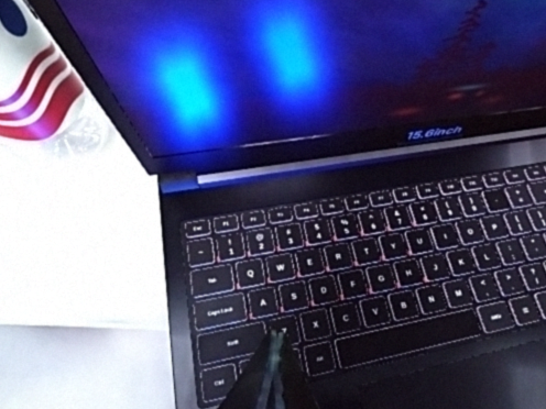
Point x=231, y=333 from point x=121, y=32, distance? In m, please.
0.144
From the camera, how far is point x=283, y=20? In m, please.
0.126
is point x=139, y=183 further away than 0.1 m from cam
yes
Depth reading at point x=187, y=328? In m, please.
0.176
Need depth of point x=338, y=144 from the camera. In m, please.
0.197
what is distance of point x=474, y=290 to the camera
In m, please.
0.179
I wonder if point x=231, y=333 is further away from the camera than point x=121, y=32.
yes
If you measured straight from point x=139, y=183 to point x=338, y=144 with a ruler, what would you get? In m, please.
0.143
